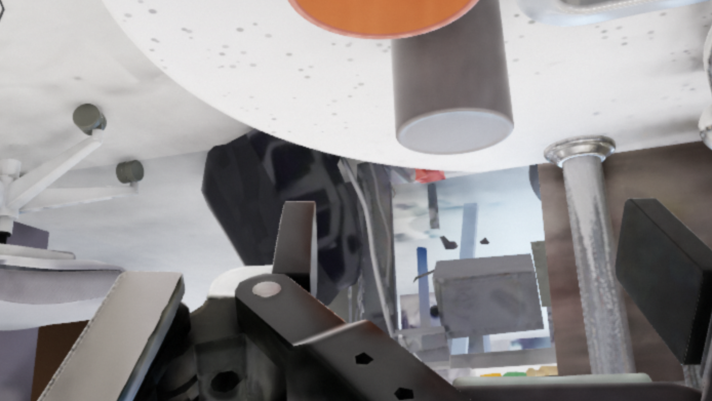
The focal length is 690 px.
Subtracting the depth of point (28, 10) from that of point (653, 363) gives -84.7 cm.
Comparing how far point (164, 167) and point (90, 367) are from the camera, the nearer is point (90, 367).
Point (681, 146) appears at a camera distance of 43.5 cm.
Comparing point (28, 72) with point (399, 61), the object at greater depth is point (28, 72).
